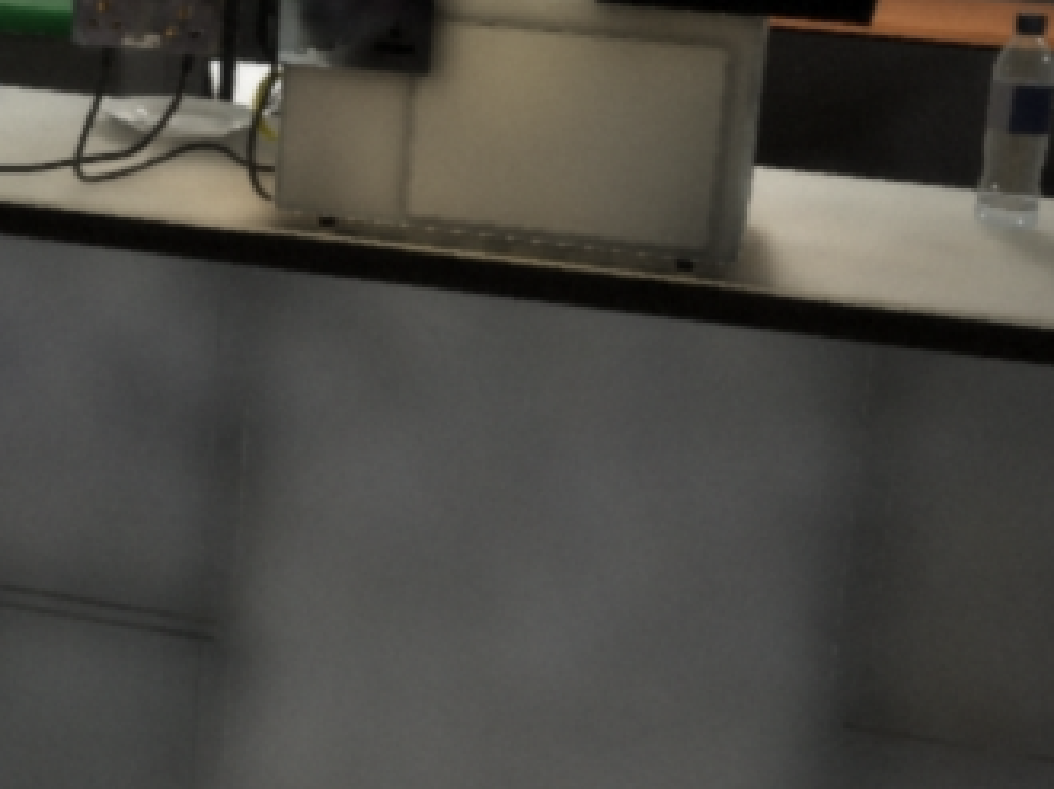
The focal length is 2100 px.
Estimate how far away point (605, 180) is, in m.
1.916
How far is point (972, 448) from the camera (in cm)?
187.9
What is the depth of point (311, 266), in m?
1.983
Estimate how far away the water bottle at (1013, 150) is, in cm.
218.6
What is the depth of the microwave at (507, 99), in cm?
192.5
